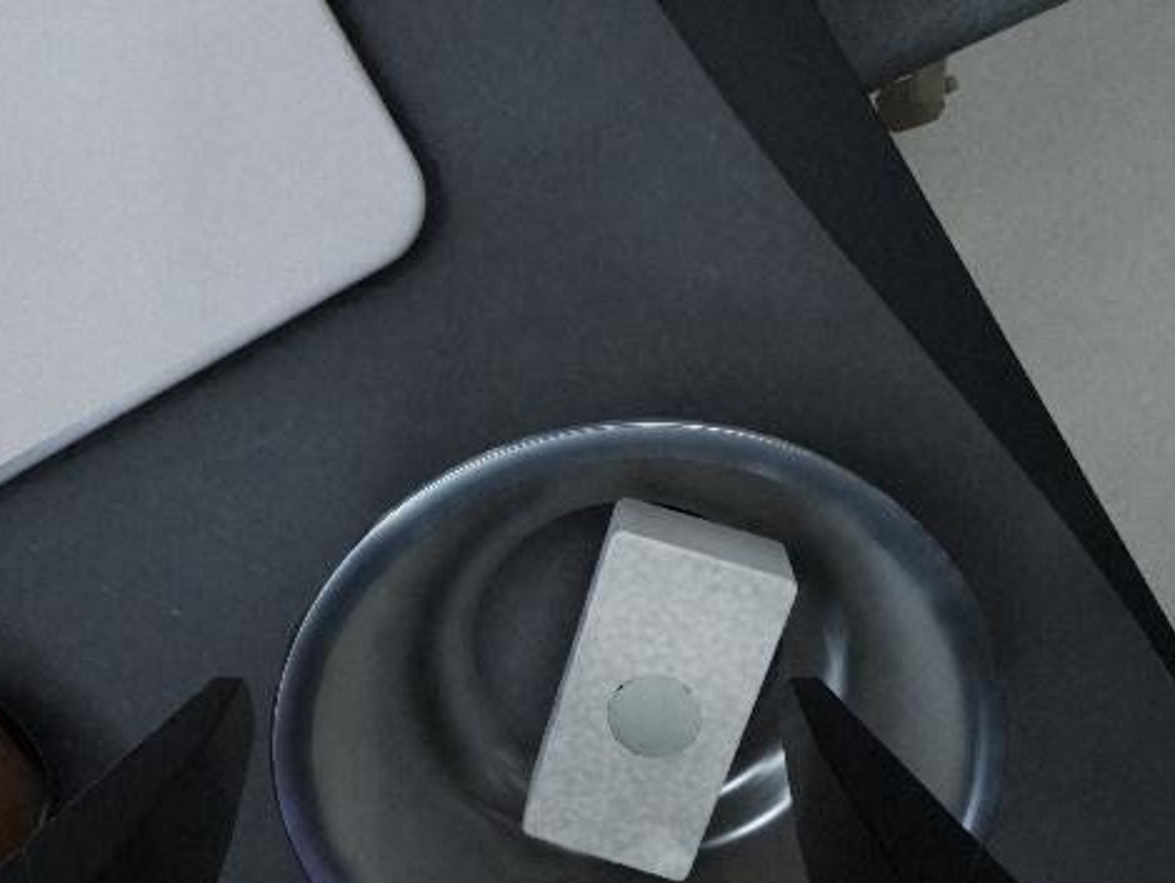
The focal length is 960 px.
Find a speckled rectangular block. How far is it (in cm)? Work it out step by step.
Position in the image: (661, 681)
Edges: (609, 859), (714, 523)
Size in the image = √((714 − 609)² + (859 − 523)²) = 352 px
True size ≈ 7.3 cm
Distance from the camera = focal length × true size ÷ size in the image = 960 × 7.3 ÷ 352 = 19.9 cm
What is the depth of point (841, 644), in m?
0.20
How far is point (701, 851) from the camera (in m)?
0.21
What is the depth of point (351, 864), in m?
0.18
